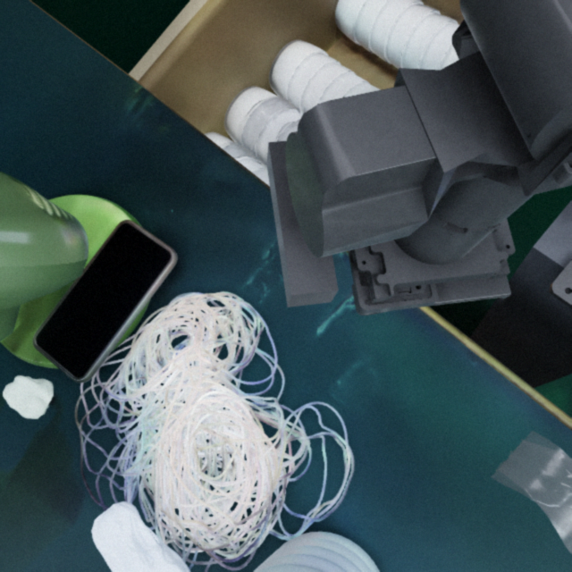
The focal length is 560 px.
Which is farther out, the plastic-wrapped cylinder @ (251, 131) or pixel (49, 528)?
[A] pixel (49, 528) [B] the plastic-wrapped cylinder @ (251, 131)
B
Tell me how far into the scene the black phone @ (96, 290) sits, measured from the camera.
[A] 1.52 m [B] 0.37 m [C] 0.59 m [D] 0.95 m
C
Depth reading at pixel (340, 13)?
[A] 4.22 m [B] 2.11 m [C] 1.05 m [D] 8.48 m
C
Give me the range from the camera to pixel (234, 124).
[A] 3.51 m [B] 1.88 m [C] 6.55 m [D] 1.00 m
D
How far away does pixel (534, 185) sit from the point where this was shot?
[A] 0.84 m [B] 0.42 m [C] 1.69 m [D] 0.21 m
D
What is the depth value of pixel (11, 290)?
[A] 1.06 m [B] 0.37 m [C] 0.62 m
B
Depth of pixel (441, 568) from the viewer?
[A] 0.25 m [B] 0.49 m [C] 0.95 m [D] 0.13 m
B
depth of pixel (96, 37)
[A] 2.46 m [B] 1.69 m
B
